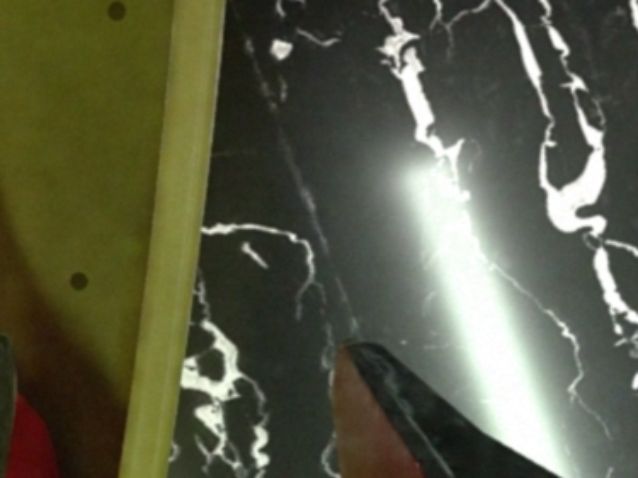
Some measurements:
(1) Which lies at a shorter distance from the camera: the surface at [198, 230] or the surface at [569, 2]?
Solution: The surface at [198, 230].
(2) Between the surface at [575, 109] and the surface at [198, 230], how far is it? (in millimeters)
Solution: About 197 mm.
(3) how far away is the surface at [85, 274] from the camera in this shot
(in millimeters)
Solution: About 357 mm.
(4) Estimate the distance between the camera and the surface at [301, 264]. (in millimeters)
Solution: About 359 mm.
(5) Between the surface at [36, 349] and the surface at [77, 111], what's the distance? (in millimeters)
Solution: About 78 mm.
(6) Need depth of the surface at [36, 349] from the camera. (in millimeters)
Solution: About 358 mm.
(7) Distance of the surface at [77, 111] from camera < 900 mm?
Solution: Yes.
